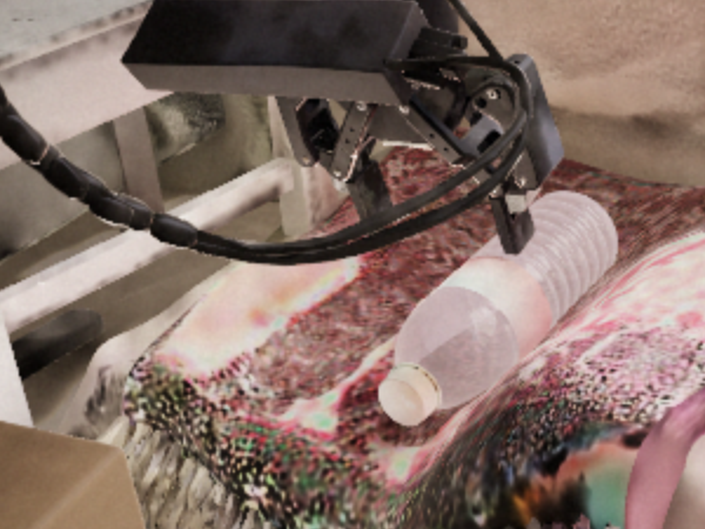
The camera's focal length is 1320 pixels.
- Give the 3D distance separating pixel x=69, y=450 and pixel x=177, y=429.
- 47.5 cm
- From the camera, how far is pixel x=69, y=450?
- 26.0 cm
- Camera-to-pixel x=630, y=123 range?
- 90.7 cm
- Say the depth of pixel x=177, y=429.
- 73.0 cm
- Work out how far pixel x=66, y=403 is from the camera's viewpoint.
- 92.6 cm
- pixel x=139, y=280 further than 190 cm from cam
Return a boolean.
- False
